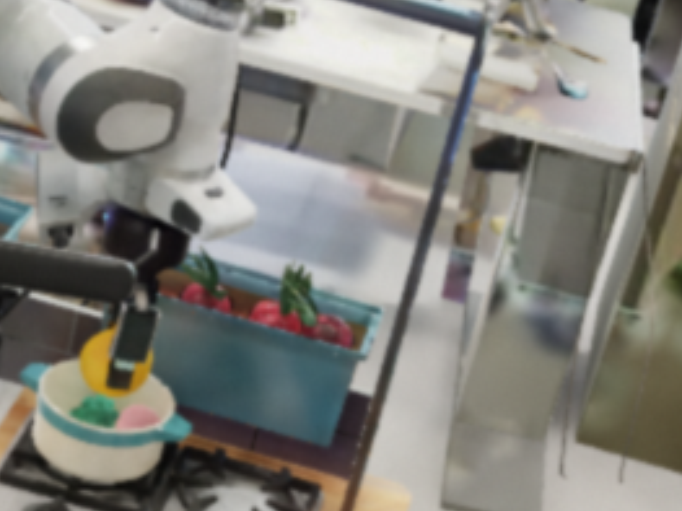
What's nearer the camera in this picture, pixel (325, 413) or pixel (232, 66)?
Pixel (232, 66).
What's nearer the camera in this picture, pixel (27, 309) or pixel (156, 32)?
Pixel (156, 32).
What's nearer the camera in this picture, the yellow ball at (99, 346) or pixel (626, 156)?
The yellow ball at (99, 346).
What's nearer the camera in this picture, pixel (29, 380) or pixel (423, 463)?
Pixel (29, 380).
